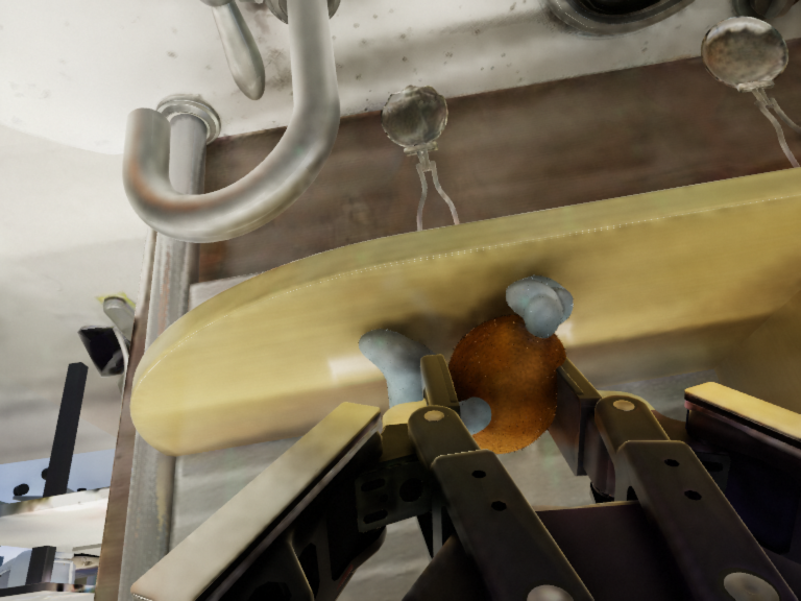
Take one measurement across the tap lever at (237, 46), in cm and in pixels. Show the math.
Actual size ≈ 1.7 cm
Opposite edges: (224, 52), (254, 39)
Size in pixels = sqrt((254 - 224)^2 + (52 - 39)^2) = 33 px
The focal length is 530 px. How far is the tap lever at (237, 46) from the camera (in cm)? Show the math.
Depth = focal length * actual size / size in pixels = 530 * 1.7 / 33 = 27.3 cm
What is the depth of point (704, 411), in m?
0.115
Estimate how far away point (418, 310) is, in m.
0.164
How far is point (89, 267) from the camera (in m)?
1.418
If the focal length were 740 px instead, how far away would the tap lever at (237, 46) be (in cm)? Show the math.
Depth = focal length * actual size / size in pixels = 740 * 1.7 / 33 = 38.1 cm
